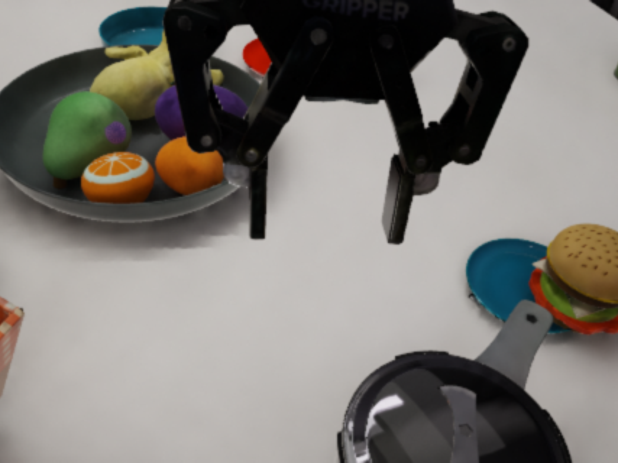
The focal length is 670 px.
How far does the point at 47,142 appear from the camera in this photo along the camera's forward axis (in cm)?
54.9

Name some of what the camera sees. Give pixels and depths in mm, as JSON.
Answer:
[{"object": "green pear-shaped toy", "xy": [99, 133], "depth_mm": 556}, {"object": "toy hamburger", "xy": [602, 259], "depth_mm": 462}]

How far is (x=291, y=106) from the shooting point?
0.866ft

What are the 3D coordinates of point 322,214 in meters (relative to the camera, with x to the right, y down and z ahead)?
(0.011, -0.014, 0.580)

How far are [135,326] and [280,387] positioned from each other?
11.3cm

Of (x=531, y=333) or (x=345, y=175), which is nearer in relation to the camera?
(x=531, y=333)

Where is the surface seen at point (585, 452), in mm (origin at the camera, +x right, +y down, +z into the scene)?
(179, 143, 433)

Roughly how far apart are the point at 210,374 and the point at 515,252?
27.3cm

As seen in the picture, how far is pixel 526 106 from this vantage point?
738 mm

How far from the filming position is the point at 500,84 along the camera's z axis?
269mm

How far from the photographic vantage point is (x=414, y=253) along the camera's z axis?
0.55 meters

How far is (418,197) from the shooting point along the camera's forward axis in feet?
1.99

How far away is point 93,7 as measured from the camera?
2.685 ft

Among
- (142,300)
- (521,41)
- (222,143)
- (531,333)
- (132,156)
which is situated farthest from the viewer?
(132,156)

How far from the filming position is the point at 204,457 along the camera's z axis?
1.345 ft

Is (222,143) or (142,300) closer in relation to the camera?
(222,143)

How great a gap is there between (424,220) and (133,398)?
0.29 m

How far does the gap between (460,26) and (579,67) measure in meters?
0.62
